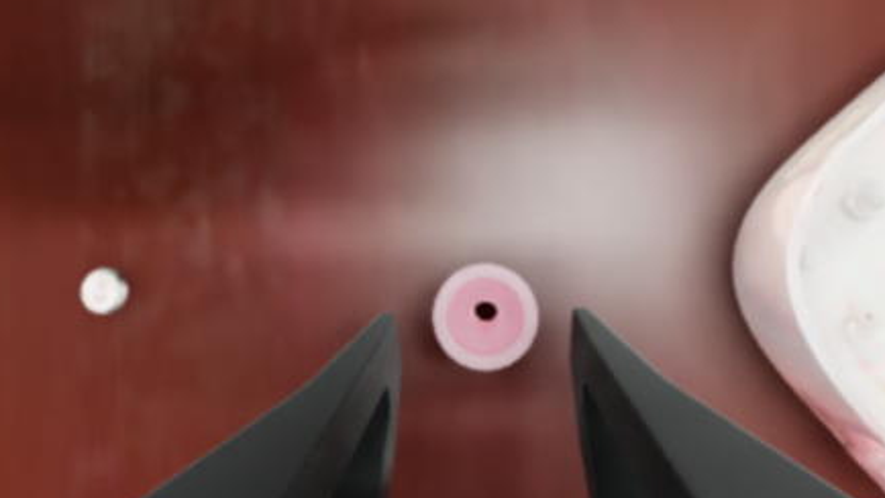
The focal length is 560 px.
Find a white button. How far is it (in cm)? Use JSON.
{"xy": [102, 294], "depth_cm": 15.1}
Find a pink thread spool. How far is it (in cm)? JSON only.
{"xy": [496, 335], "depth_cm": 12.6}
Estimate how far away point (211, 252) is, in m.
0.154
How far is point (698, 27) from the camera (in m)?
0.154
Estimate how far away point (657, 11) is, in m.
0.155
